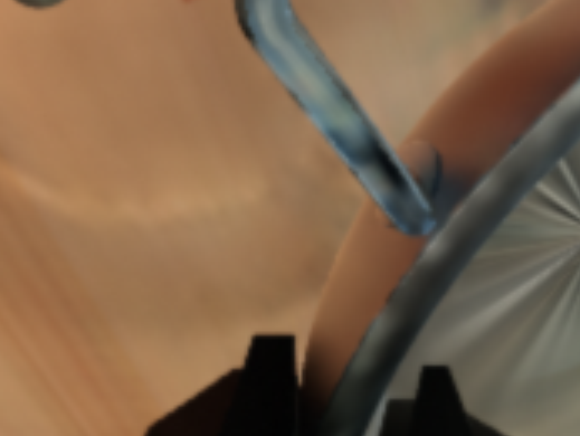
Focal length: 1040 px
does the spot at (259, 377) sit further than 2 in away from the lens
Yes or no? Yes
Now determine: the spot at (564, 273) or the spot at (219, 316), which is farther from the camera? The spot at (219, 316) is deeper.
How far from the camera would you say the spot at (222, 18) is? Estimated at 5.8 in.
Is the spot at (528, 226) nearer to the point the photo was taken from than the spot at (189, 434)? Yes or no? No
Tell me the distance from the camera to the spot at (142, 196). Roughly 6.3 in from the viewpoint.
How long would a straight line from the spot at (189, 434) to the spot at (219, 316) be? Roughly 3.8 in in a straight line.
